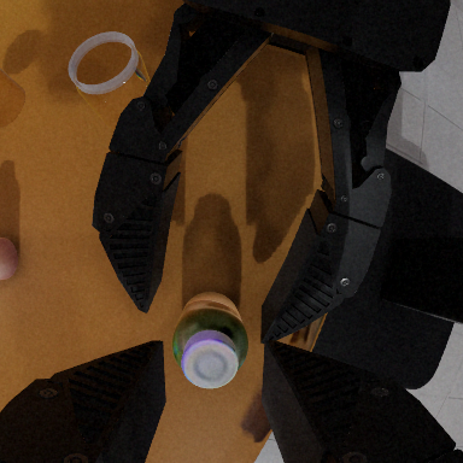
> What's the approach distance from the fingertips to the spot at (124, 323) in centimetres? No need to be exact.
That'd be 8 cm.
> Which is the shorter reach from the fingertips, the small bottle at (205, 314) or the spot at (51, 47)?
the small bottle at (205, 314)
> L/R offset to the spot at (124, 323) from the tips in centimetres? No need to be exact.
6 cm left, more or less.
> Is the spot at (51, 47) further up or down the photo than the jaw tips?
In the photo, the spot at (51, 47) appears further up.
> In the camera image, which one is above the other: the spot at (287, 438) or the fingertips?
In the camera image, the fingertips are above the spot at (287, 438).
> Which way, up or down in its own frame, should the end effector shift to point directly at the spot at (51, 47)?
Go up.
